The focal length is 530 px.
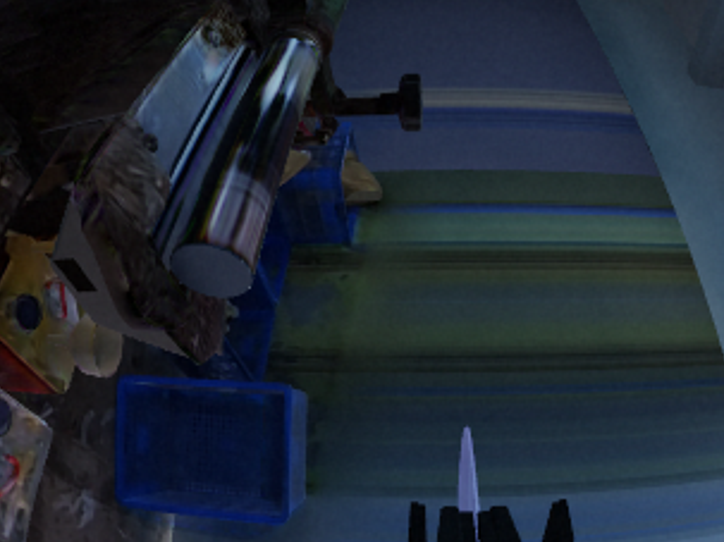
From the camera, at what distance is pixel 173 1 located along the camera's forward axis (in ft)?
0.933

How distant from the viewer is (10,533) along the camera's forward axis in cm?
64.6

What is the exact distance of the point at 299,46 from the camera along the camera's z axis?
0.298m

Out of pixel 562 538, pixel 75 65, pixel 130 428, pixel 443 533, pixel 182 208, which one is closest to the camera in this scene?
pixel 443 533

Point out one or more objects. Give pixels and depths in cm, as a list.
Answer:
- translucent plastic cup (96, 354): 84.3 cm
- empty blue plastic basket (249, 450): 182.2 cm

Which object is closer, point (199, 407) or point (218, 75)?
point (218, 75)

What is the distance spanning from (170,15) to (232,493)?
1.800 m

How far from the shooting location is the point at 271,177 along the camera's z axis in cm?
23.8

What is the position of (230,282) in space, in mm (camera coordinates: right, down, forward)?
(-55, 5, 219)

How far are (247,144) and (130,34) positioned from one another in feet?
0.505

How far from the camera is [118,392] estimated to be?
5.103 feet

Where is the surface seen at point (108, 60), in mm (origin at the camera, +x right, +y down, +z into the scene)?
(-179, -146, 324)

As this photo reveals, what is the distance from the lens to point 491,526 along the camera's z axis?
9.9 centimetres

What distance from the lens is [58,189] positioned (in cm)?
104.3

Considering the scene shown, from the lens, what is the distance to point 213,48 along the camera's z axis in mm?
265

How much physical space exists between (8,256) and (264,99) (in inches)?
29.19

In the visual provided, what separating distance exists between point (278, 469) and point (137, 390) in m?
0.572

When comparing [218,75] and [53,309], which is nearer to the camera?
[218,75]
